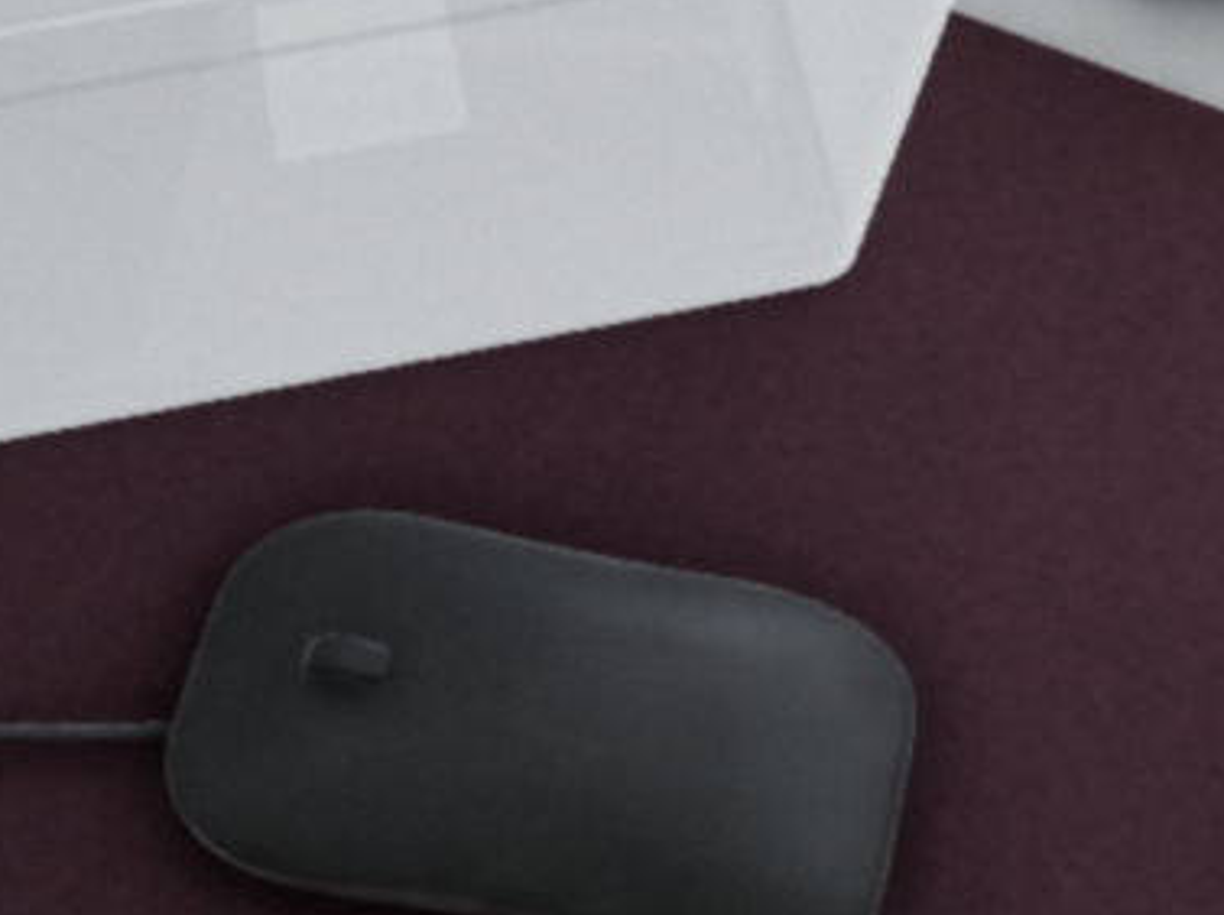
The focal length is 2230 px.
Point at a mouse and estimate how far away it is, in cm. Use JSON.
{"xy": [605, 728], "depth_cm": 36.1}
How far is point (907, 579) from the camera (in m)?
0.42
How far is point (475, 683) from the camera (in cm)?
36.7
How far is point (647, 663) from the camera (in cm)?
36.6
